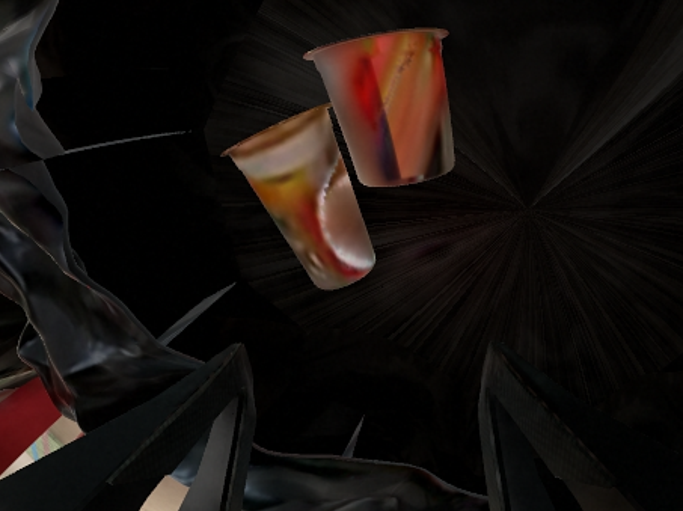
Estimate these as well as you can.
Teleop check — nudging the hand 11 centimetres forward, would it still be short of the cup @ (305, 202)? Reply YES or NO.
NO
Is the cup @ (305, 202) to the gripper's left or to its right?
Compared with the jaws, the cup @ (305, 202) is off to the left.
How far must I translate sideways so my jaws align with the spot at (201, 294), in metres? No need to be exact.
To be in line with the spot at (201, 294), the fingertips should slide 0.11 metres left.
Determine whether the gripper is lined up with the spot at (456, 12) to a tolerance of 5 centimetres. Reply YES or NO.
NO
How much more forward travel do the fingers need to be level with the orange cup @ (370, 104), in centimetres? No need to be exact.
Along the gripper's pointing direction, the orange cup @ (370, 104) lies ahead of the fingertips by 8 centimetres.
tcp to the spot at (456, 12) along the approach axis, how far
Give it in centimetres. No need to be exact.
Only counting the approach direction, the spot at (456, 12) is forward of the fingertip plane by 13 centimetres.
